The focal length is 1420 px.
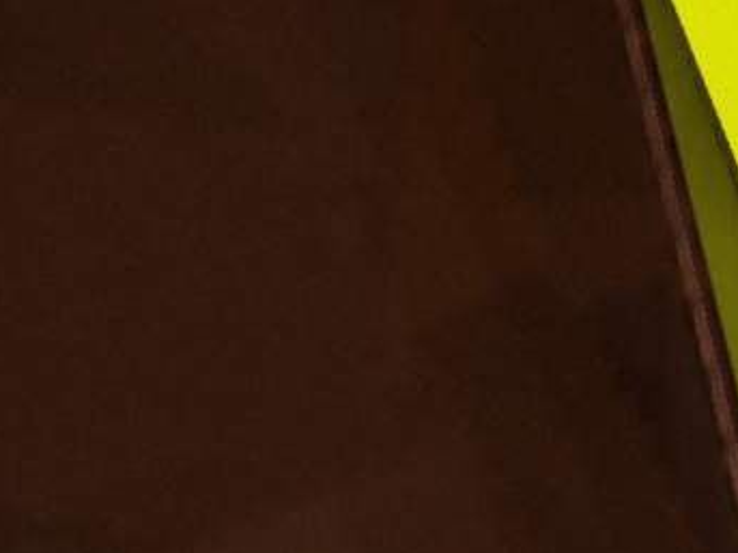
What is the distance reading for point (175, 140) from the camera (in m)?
0.06

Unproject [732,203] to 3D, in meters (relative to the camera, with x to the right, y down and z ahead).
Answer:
(0.032, -0.006, 0.127)

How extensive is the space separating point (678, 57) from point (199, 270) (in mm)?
82

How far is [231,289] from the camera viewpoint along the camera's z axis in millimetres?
60

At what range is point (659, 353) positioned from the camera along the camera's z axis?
0.226ft

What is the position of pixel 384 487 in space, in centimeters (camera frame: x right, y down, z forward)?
(0.1, 0.9, 6.2)

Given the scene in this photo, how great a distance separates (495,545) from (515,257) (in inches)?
0.52

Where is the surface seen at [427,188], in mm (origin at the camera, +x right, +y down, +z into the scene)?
(3, -4, 65)

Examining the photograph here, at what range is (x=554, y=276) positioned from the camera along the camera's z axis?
0.220 ft

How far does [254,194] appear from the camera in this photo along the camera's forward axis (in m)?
0.06

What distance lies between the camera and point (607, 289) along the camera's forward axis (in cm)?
6.8

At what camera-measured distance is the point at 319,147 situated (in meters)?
0.06

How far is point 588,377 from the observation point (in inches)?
2.63

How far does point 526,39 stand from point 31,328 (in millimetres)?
28

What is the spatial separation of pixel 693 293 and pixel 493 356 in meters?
0.01

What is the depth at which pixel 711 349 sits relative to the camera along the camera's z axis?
0.07 m
